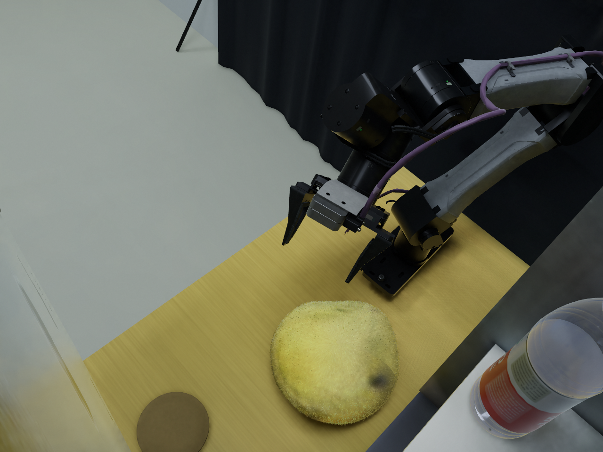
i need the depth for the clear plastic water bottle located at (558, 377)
37 cm
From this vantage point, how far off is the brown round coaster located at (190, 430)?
77 cm
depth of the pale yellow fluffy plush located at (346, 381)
73 cm
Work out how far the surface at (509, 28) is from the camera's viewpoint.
130 cm
